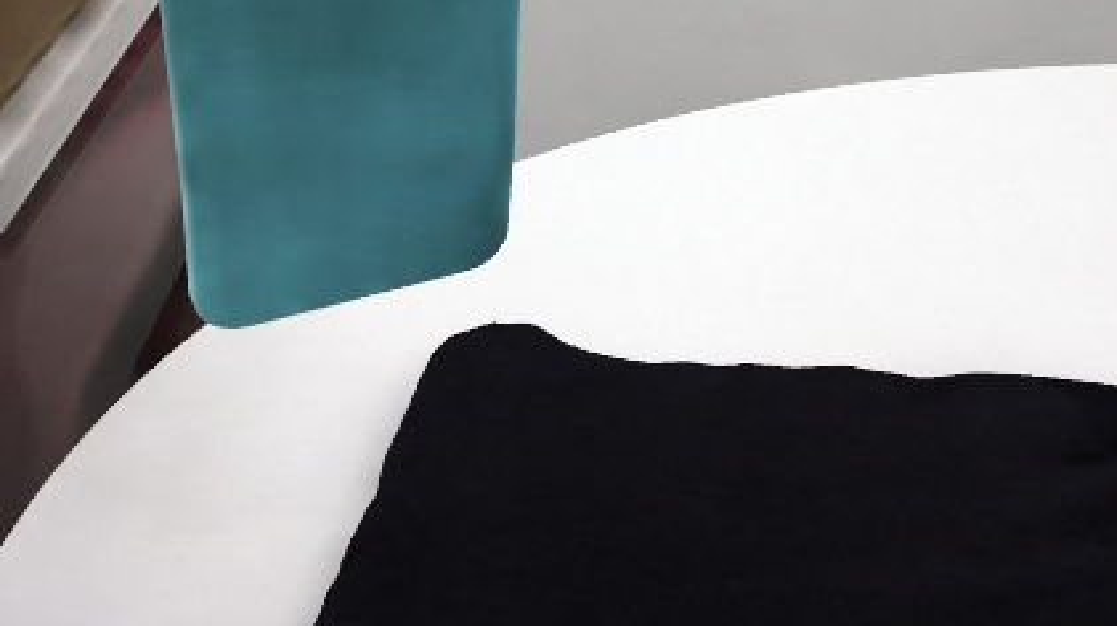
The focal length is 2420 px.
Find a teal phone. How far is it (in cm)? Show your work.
Location: (372, 46)
Endpoints: (167, 64), (519, 28)
Size in pixels = √((519 − 167)² + (64 − 28)²) = 354 px
True size ≈ 7.1 cm
Distance = focal length × true size / size in pixels = 2420 × 7.1 / 354 = 48.5 cm
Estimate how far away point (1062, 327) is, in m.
0.74
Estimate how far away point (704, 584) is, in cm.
57.8
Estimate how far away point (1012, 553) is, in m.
0.60
